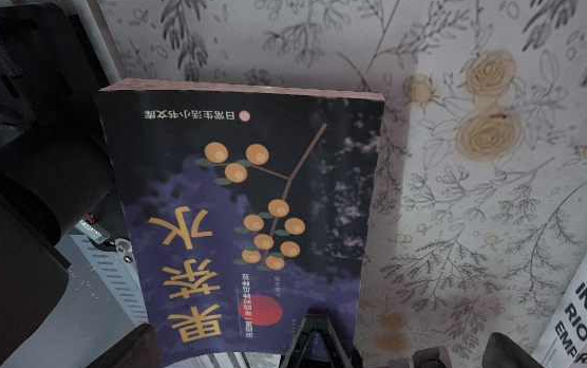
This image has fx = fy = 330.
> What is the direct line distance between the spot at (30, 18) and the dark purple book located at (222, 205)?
150 mm
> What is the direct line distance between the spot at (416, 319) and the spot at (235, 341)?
184 mm
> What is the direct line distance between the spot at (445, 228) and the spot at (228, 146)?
181 mm
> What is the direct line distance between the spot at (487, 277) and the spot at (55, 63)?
355 mm
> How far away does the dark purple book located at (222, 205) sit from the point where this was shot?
202 mm
